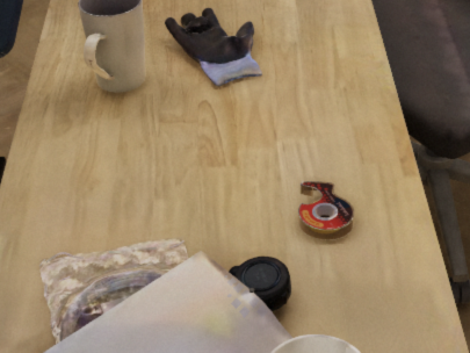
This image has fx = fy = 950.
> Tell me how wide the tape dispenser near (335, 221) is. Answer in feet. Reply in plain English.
The real-world width of the tape dispenser near (335, 221) is close to 0.2 ft.
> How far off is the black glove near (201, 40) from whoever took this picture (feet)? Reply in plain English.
The distance from the camera to the black glove near (201, 40) is 4.6 ft.
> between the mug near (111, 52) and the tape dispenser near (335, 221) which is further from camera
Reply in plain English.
Between the mug near (111, 52) and the tape dispenser near (335, 221), the object deeper in the scene is the mug.
